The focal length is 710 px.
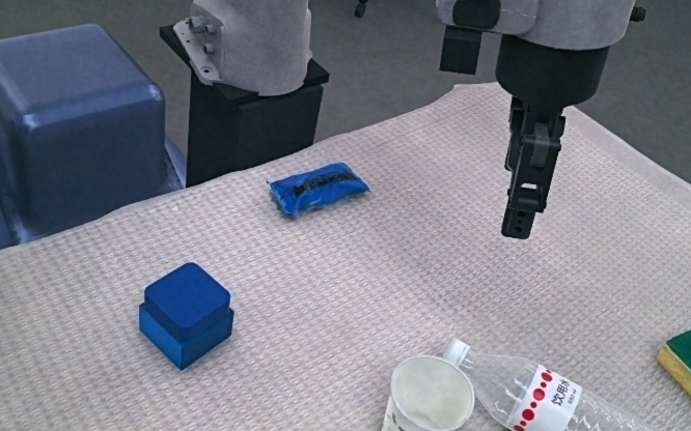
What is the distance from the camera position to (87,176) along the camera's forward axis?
919mm

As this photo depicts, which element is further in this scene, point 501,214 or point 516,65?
point 501,214

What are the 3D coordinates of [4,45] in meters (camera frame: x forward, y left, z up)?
(0.916, 0.447, 0.224)

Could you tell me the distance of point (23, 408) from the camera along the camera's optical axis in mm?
594

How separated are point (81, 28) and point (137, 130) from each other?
7.32 inches

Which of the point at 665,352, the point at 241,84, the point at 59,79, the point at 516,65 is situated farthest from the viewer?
the point at 241,84

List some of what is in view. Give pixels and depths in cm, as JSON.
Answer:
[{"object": "white paper cup", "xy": [438, 403], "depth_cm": 63.6}, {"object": "blue block", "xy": [178, 313], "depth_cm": 62.1}, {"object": "blue packet", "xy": [331, 190], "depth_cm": 83.3}]

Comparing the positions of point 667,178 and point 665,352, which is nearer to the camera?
point 665,352

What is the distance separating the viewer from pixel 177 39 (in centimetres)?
103.4

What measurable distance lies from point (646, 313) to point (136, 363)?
55.8 centimetres

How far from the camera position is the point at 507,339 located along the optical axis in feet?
2.463

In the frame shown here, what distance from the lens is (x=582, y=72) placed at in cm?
49.5

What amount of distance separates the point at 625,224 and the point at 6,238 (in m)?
0.818

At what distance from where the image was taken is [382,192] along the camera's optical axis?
0.888 m

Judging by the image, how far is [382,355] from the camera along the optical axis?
2.309ft

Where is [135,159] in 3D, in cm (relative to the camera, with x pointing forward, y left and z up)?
(95.2, 28.4, 7.7)

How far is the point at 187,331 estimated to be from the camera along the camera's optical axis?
61.6cm

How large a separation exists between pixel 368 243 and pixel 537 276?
19.8 centimetres
